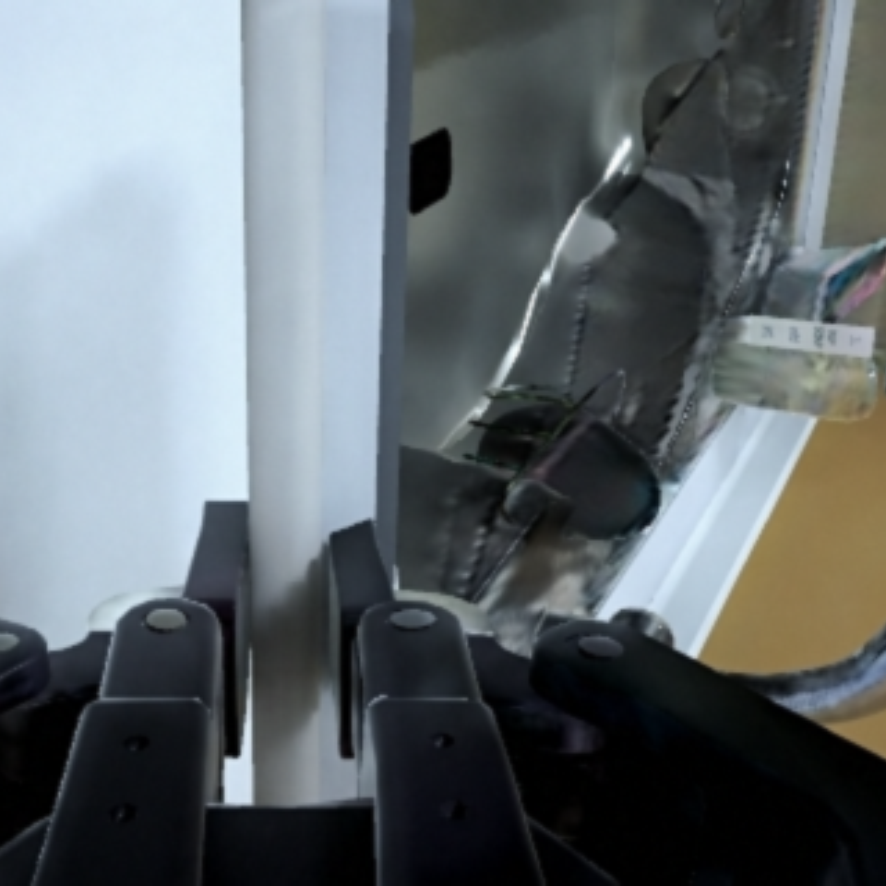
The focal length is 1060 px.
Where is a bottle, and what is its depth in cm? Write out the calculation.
Location: (793, 383)
Opposite edges: (791, 412), (801, 321)
Span in the image = √((801 - 791)² + (412 - 321)²) = 92 px
Physical span ≈ 8.4 cm
Distance = focal length · physical span / span in the image = 1060 · 8.4 / 92 = 96.8 cm
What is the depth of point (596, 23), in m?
1.079
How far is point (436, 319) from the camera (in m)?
0.924
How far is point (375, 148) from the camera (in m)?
0.137
